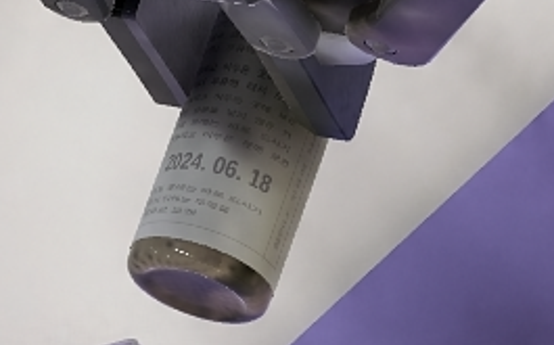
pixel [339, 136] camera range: 84.9cm
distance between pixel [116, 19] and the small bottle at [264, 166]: 3.5cm
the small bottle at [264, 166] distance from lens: 84.4cm
